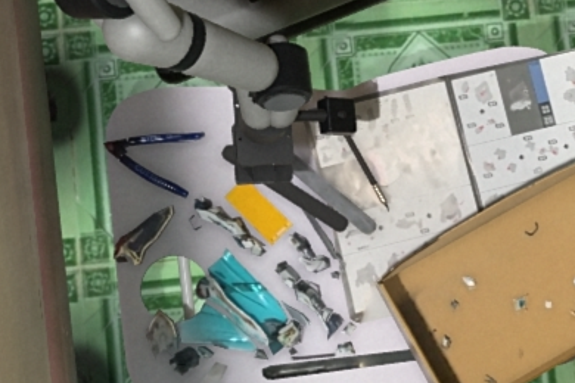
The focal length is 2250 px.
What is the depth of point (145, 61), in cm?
229.7
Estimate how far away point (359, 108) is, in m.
2.817
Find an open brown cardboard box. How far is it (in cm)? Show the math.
Location: (538, 267)
Endpoints: (479, 213), (566, 359)
Size in pixels = √((566 − 479)² + (359 − 213)²) = 170 px
True size ≈ 20.5 cm
Depth = focal length × true size / size in pixels = 2250 × 20.5 / 170 = 271.3 cm
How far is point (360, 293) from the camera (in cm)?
277.9
